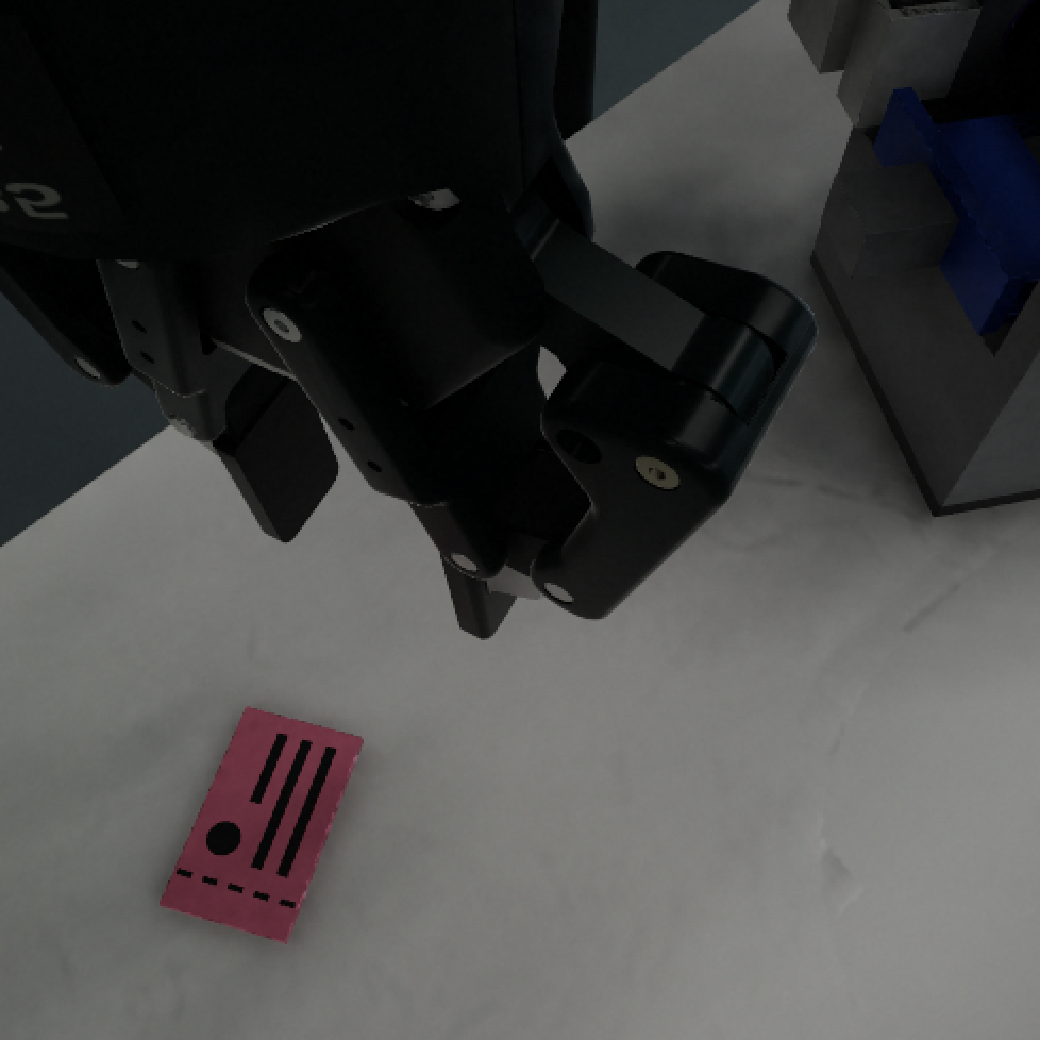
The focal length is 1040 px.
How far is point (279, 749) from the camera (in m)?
0.281
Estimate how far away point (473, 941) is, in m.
0.260
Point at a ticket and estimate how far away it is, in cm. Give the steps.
Position in the image: (249, 824)
Edges: (223, 924), (299, 721)
Span in the image = √((299 − 223)² + (924 − 721)²) = 217 px
True span ≈ 5.6 cm
Depth = focal length × true span / span in the image = 1040 × 5.6 / 217 = 26.8 cm
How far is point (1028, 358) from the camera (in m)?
0.260
